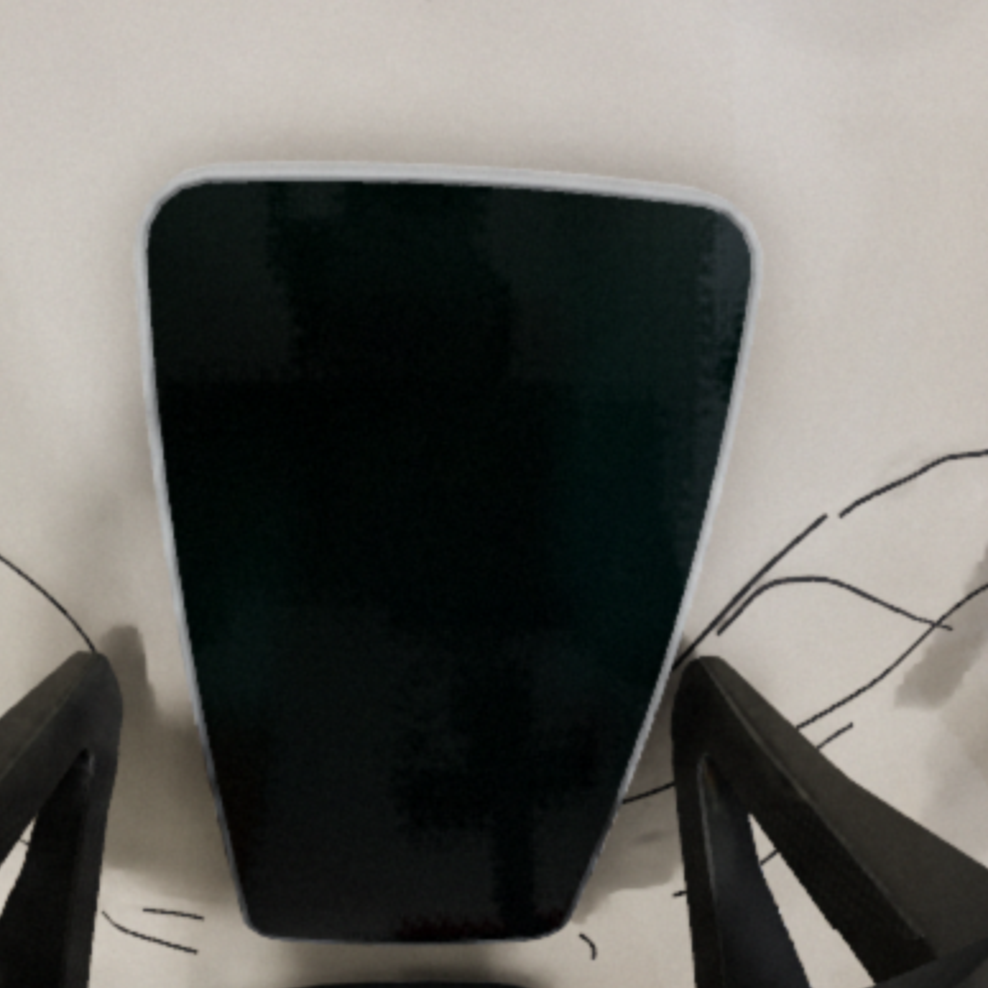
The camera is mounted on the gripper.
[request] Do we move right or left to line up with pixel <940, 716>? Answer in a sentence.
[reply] It's right for pixel <940, 716>.
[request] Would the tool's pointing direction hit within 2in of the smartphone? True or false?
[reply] true
